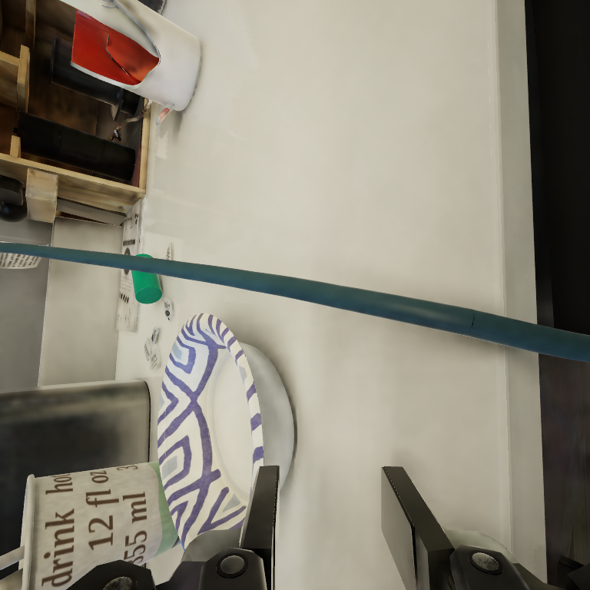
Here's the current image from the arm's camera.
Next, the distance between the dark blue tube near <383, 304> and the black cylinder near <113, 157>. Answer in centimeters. Approx. 53.4 cm
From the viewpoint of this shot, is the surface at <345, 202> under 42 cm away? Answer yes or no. Yes
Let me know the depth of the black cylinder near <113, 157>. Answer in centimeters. Approx. 49.0 cm
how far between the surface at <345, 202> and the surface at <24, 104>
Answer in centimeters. Approx. 52.4 cm
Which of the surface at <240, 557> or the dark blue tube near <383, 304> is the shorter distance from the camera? The surface at <240, 557>
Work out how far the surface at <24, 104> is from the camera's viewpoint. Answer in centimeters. Approx. 44.1 cm
